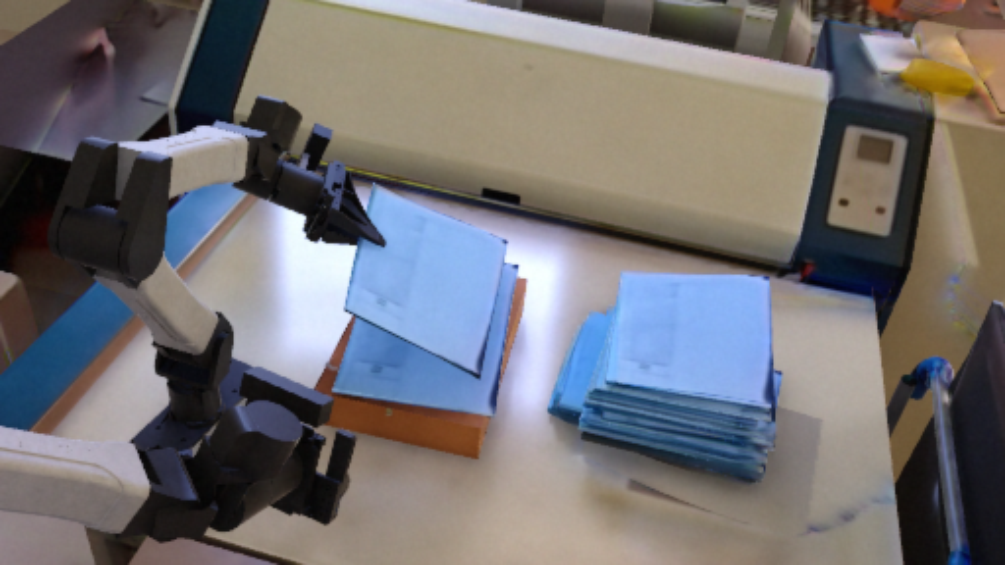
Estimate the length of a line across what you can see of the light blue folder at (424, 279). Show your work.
Physical span ≈ 19.8 cm
Endpoints: (355, 250), (494, 310)
Span in pixels = √((494 − 355)² + (310 − 250)²) = 151 px
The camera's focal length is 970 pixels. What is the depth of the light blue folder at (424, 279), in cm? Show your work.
Distance from the camera = focal length × physical span / span in pixels = 970 × 19.8 / 151 = 127.2 cm
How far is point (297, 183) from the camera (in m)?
1.24
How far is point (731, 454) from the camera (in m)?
1.21
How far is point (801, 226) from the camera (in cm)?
161.3
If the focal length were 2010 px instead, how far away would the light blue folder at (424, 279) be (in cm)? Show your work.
Distance from the camera = focal length × physical span / span in pixels = 2010 × 19.8 / 151 = 263.6 cm
